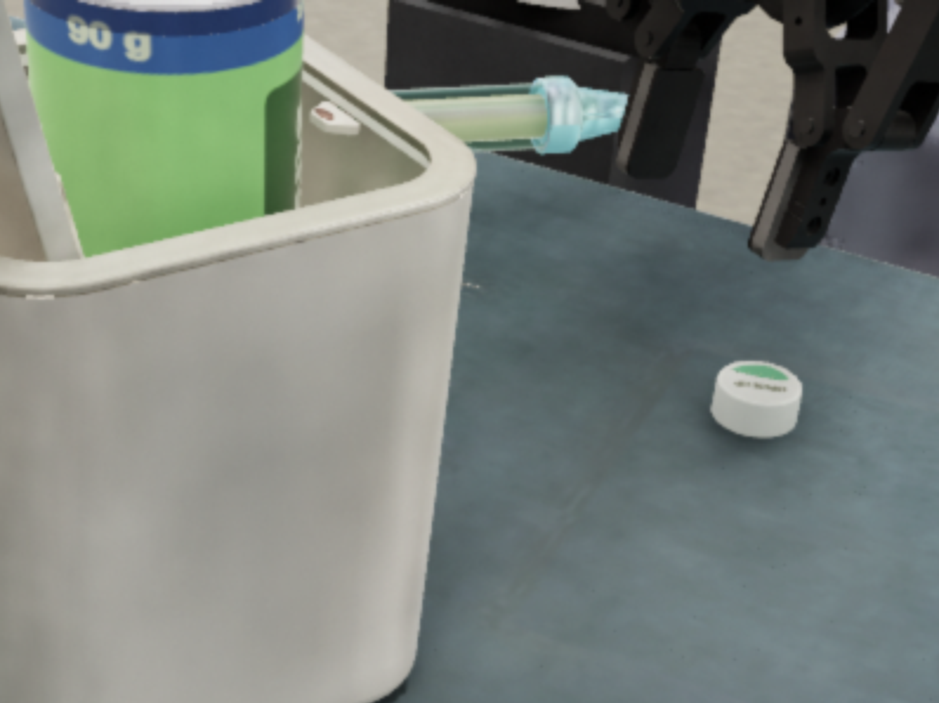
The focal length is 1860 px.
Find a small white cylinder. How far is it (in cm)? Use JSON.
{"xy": [749, 383], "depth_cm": 66.5}
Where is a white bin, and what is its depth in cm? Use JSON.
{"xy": [244, 451], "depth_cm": 44.6}
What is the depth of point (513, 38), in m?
0.973
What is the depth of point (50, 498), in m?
0.425
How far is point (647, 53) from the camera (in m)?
0.602
